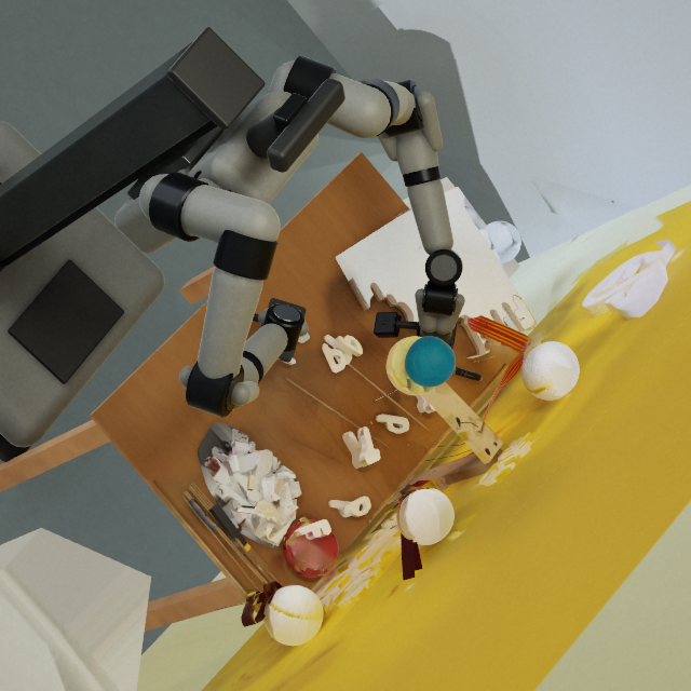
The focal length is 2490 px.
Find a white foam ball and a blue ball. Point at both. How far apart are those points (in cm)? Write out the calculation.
White foam ball: pixel (298, 622), depth ≈ 411.1 cm
Blue ball: pixel (429, 366), depth ≈ 409.6 cm
Gap across the image ≈ 47.4 cm
Depth gap = 411.1 - 409.6 = 1.5 cm
Distance = √(gap across the image² + depth gap²) = √(47.4² + 1.5²) = 47.4 cm
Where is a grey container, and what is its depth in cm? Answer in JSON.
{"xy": [220, 436], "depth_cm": 431.6}
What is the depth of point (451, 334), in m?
4.393
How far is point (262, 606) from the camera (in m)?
4.176
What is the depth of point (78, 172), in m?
4.198
